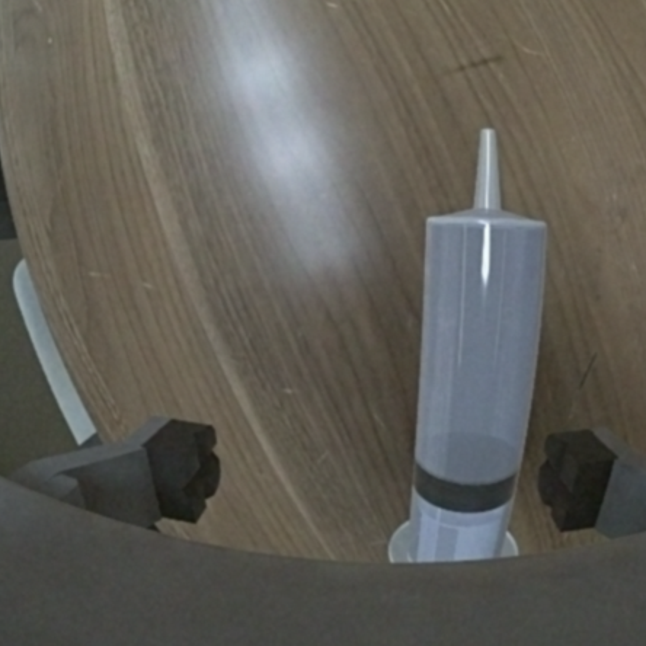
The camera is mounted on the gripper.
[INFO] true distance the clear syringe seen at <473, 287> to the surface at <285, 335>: 3.7 inches.
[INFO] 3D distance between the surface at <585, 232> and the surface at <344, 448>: 6.2 inches.
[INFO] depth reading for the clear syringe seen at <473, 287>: 5.2 inches.
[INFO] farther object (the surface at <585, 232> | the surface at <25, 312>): The surface at <25, 312>.
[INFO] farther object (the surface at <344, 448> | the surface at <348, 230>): The surface at <344, 448>.
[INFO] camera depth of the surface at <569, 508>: 2.7 inches.
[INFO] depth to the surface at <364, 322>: 7.4 inches.
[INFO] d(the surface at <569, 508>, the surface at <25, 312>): 41.3 inches.
